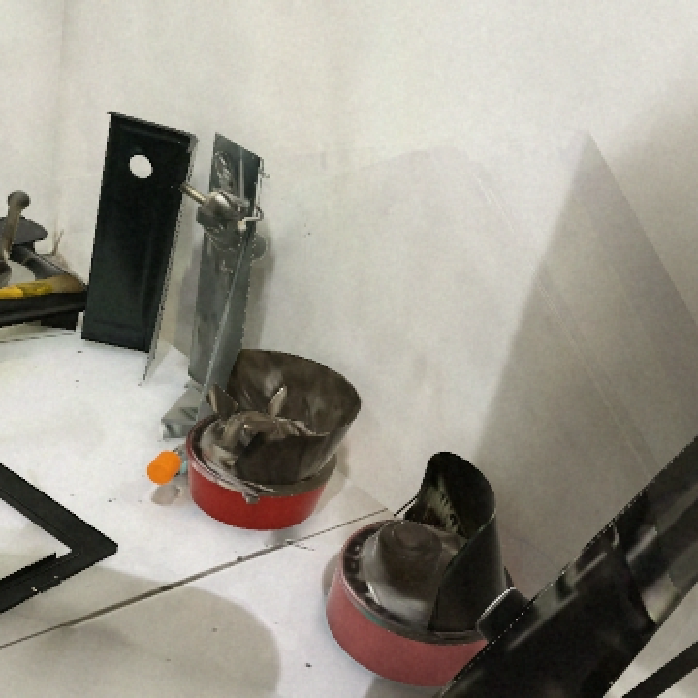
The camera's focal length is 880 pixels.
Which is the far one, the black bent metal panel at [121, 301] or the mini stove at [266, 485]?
the black bent metal panel

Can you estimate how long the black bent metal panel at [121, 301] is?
24.2 centimetres

